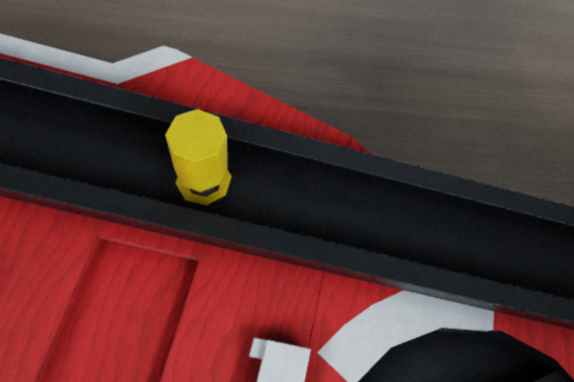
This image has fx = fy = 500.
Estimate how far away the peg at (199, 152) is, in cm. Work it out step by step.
Actual size ≈ 1.6 cm
Endpoints: (171, 160), (227, 145)
Apparent size = √((227 − 171)² + (160 − 145)²) = 58 px
Distance = focal length × actual size / apparent size = 500 × 1.6 / 58 = 13.8 cm
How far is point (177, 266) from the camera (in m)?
0.172
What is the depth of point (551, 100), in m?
0.382
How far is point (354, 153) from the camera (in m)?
0.186
